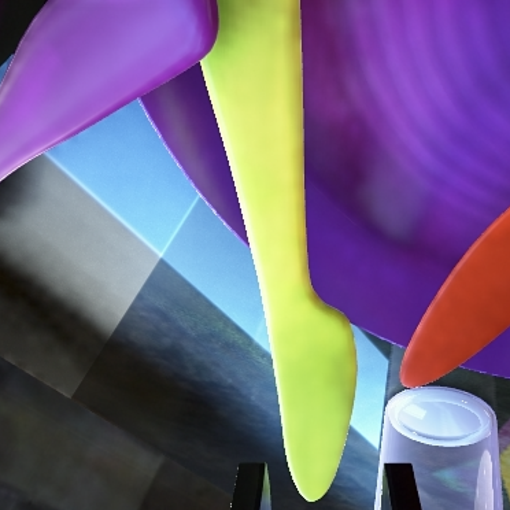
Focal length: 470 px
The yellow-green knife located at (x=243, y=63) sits 8 cm from the camera.
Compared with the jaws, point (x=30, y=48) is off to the left.
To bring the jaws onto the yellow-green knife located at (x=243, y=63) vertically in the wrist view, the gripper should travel 10 cm up.
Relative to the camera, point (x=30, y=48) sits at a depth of 8 cm.
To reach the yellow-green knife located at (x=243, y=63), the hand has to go left.
